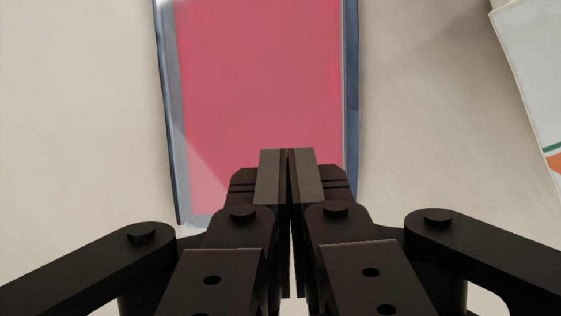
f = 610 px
For the fingers to point right at the spot at pixel x=355, y=34, the wrist-cam view says move up.
The left/right displacement of the spot at pixel x=355, y=34 relative to the tool tip is 3.0 centimeters to the right.
The z-distance from the camera to the spot at pixel x=355, y=34 is 25.2 centimeters.
